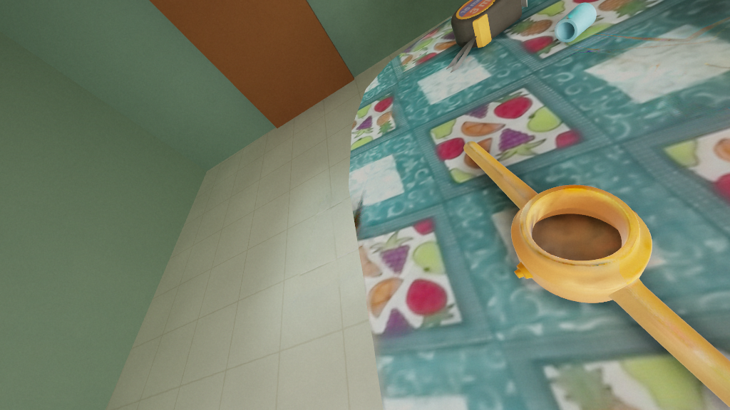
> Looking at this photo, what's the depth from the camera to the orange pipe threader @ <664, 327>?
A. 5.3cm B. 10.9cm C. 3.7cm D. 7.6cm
B.
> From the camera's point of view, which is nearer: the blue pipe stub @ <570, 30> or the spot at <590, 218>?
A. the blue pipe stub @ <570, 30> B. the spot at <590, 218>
B.
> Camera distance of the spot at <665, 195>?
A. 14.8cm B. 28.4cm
A.
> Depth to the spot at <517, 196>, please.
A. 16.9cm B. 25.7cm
A.
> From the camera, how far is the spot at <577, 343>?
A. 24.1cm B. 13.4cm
B.
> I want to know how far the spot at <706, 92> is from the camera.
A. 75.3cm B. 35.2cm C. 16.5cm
C.
